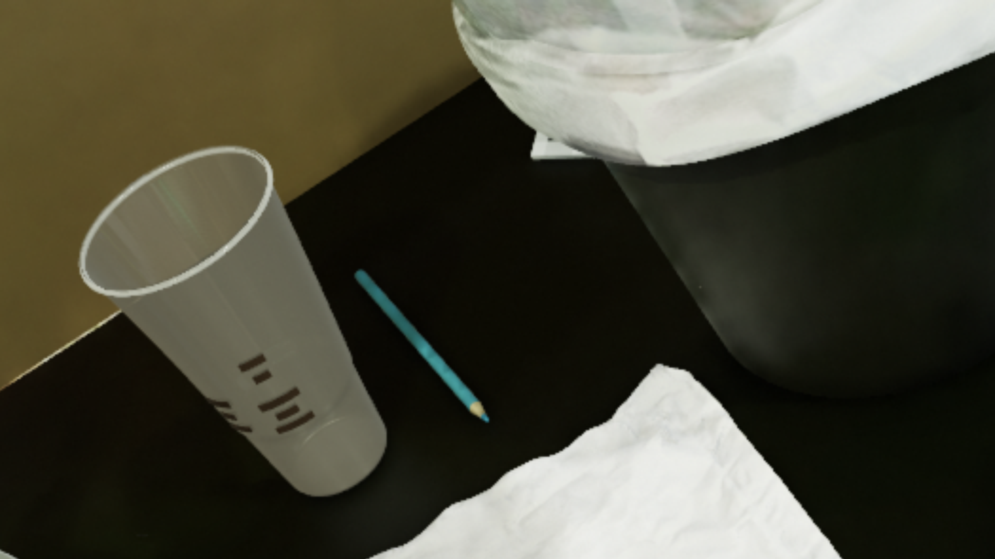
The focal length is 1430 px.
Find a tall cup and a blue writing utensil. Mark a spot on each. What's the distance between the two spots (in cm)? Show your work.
Tall cup: pixel (306, 410), depth: about 69.7 cm
Blue writing utensil: pixel (470, 398), depth: about 75.1 cm
Offset across the image: about 7.8 cm
Depth offset = 75.1 - 69.7 = 5.4 cm
Distance = sqrt(offset across the image^2 + depth offset^2) = sqrt(7.8^2 + 5.4^2) = 9.5 cm
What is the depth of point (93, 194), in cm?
89.5
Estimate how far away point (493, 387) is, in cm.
76.2
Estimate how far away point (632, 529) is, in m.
0.652
